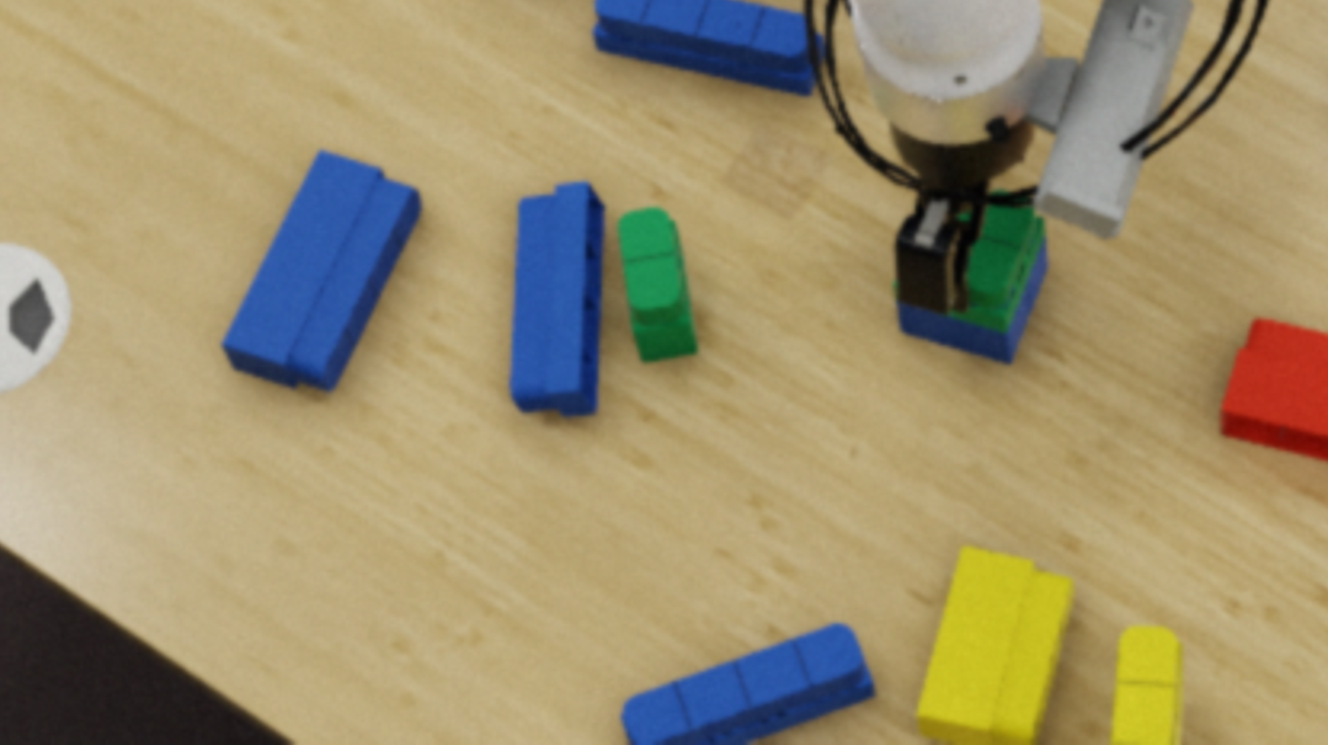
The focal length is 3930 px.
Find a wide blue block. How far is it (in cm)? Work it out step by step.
Location: (363, 247)
Edge pixels: (271, 380), (378, 166)
Size in the image = √((378 - 271)² + (380 - 166)²) = 239 px
Physical size ≈ 13.1 cm
Depth = focal length · physical size / size in the image = 3930 · 13.1 / 239 = 215.4 cm
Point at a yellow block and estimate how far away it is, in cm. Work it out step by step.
Location: (1006, 634)
Edge pixels: (937, 638), (1055, 669)
Size in the image = √((1055 - 937)² + (669 - 638)²) = 122 px
Physical size ≈ 6.1 cm
Depth = focal length · physical size / size in the image = 3930 · 6.1 / 122 = 196.5 cm
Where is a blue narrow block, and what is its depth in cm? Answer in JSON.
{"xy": [702, 39], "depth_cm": 216.5}
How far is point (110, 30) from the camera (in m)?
2.238
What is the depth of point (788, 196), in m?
2.155
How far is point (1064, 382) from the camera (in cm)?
208.8
